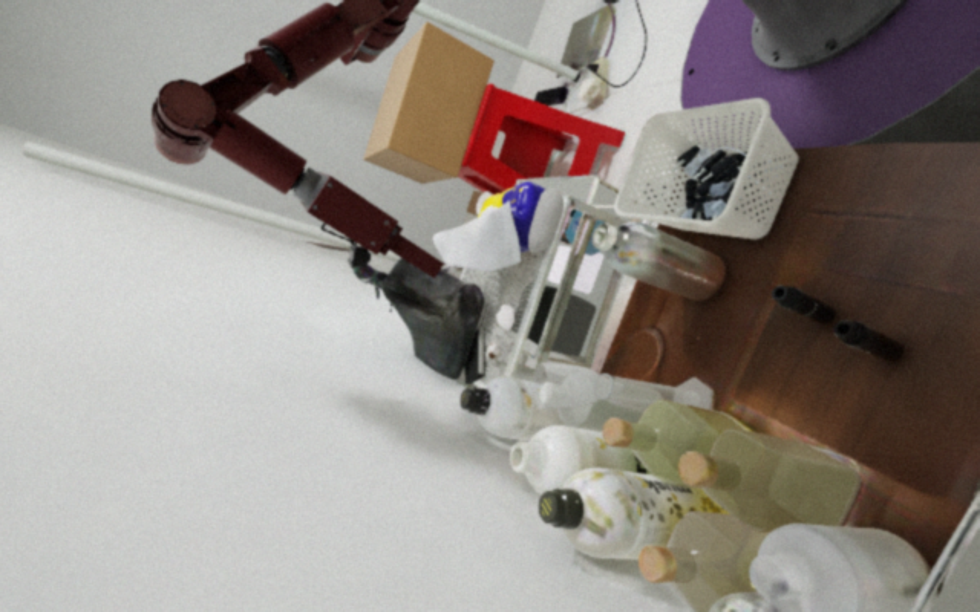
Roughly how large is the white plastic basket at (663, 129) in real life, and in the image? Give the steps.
True size ≈ 20.8 cm
Edge pixels: (635, 145), (791, 178)
Size in the image = √((791 − 635)² + (178 − 145)²) = 159 px
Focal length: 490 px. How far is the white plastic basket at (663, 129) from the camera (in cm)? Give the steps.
Distance = focal length × true size ÷ size in the image = 490 × 20.8 ÷ 159 = 64.1 cm
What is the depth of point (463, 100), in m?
1.40
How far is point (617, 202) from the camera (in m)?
0.71
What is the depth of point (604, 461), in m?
0.56
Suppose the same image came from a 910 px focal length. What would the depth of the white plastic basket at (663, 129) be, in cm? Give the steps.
Distance = focal length × true size ÷ size in the image = 910 × 20.8 ÷ 159 = 119.0 cm
